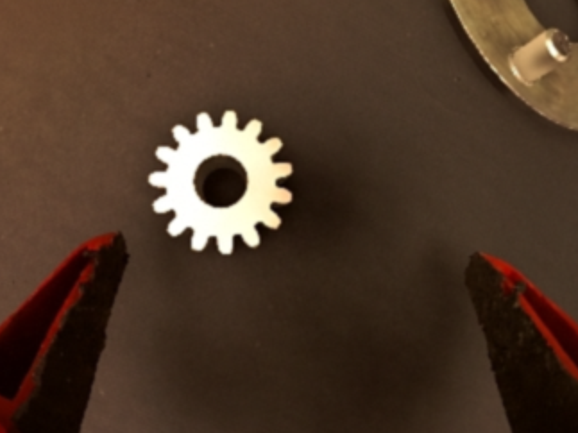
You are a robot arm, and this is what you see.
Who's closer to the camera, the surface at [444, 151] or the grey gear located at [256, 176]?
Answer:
grey gear located at [256, 176]
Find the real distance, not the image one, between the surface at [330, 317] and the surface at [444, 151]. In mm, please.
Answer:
76
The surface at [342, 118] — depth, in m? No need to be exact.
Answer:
0.15
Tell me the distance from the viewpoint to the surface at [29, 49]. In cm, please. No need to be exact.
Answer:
13
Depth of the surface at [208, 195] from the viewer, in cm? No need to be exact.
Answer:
14
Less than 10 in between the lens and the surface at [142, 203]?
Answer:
yes
